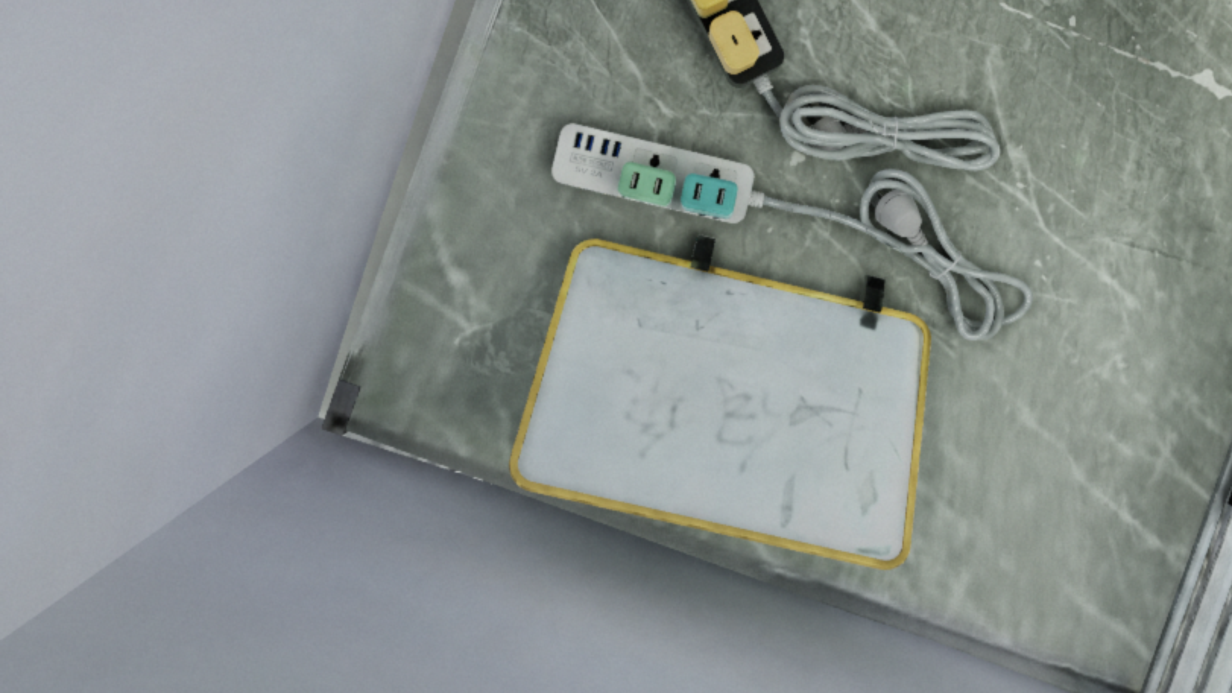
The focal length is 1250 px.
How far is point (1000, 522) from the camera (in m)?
1.05
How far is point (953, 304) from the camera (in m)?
1.02
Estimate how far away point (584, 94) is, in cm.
102.5
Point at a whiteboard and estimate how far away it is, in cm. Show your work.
Position in the image: (669, 374)
Opposite edges: (542, 346), (921, 431)
Size in pixels = sqrt((921 - 542)**2 + (431 - 346)**2) = 388 px
True size ~ 29.7 cm
Depth = focal length * true size / size in pixels = 1250 * 29.7 / 388 = 95.7 cm
